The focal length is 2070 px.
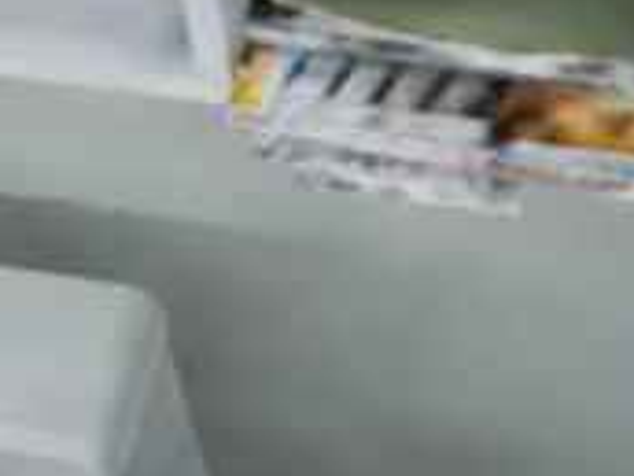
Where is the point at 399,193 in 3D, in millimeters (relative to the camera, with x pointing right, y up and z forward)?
(36, 19, 911)

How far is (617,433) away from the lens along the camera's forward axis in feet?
5.848

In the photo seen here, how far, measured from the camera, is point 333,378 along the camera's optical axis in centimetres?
181.6

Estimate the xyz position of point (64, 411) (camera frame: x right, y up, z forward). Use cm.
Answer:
(-16.2, -11.1, 131.9)

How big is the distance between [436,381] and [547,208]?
30.0 centimetres

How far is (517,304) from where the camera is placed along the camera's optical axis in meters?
1.645

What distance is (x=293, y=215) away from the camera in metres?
1.611

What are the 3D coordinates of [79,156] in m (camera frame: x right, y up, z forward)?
(-0.186, 0.063, 1.609)

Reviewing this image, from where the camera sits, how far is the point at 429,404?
1.815 m

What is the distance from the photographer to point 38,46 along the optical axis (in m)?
0.971

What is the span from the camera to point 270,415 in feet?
6.243

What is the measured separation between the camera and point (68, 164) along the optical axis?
1.622 meters

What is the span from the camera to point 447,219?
1.566 meters
